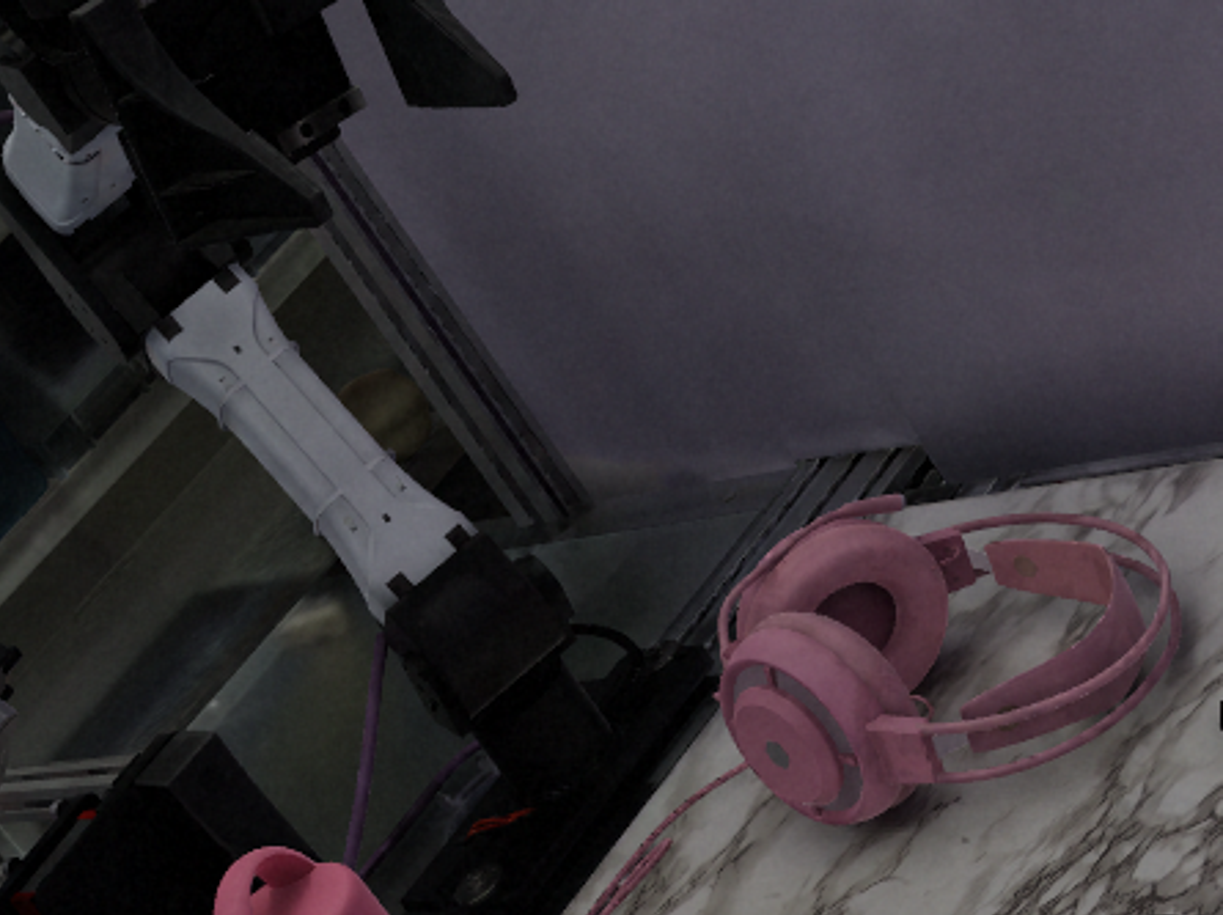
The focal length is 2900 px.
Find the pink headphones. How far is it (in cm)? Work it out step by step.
Position in the image: (845, 682)
Endpoints: (720, 704), (1167, 565)
Size in pixels = √((1167 − 720)² + (704 − 565)²) = 468 px
Physical size ≈ 22.1 cm
Distance from the camera = focal length × physical size ÷ size in pixels = 2900 × 22.1 ÷ 468 = 136.9 cm
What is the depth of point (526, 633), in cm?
148.1
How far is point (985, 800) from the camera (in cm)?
133.6
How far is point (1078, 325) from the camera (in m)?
1.51
